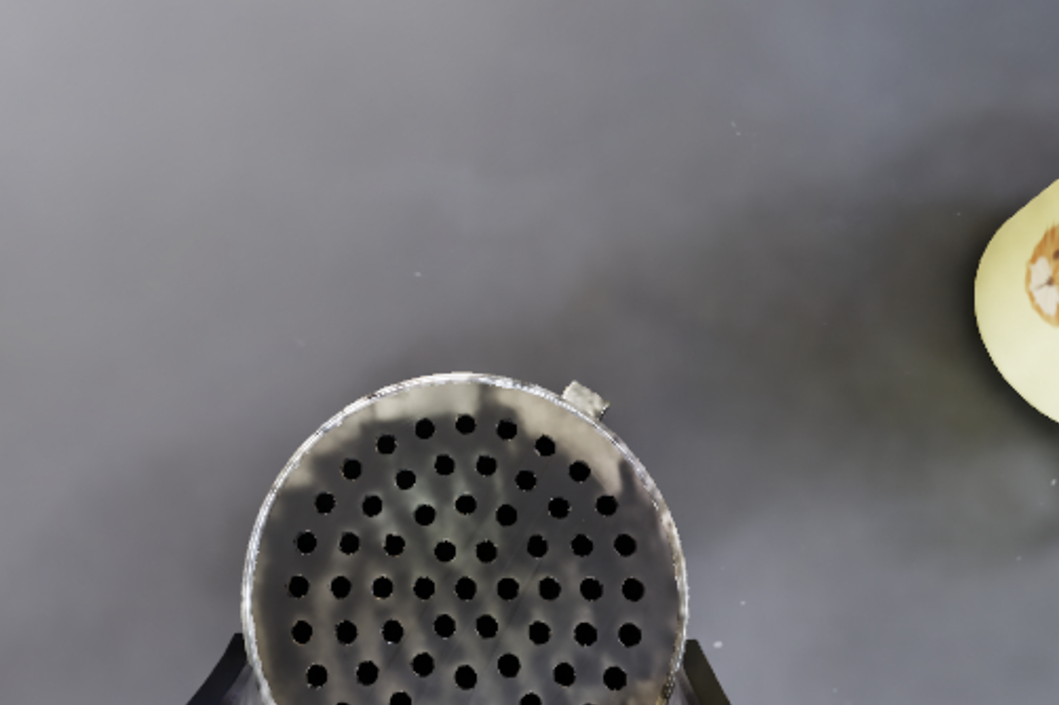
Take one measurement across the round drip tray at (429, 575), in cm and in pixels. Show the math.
Physical size ≈ 9.2 cm
Edges: (240, 604), (689, 604)
Apparent size = 689 − 240 = 449 px
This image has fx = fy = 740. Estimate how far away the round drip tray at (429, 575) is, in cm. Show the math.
Distance = focal length × physical size / apparent size = 740 × 9.2 / 449 = 15.2 cm
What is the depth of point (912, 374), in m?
0.24
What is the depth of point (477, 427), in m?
0.16
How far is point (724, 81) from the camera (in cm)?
27.1
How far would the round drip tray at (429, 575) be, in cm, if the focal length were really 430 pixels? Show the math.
Distance = focal length × physical size / apparent size = 430 × 9.2 / 449 = 8.8 cm
